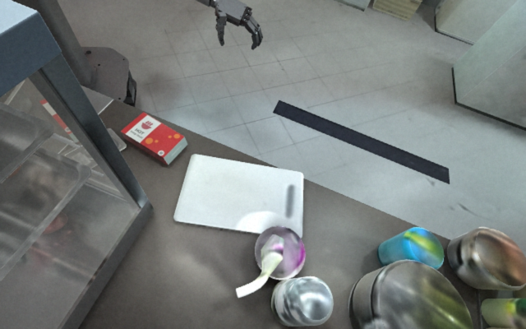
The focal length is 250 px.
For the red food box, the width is 11.6 cm.
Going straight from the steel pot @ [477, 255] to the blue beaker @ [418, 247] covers 25.1 cm.
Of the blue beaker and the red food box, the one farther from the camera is the red food box.
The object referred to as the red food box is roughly 19.3 cm long.
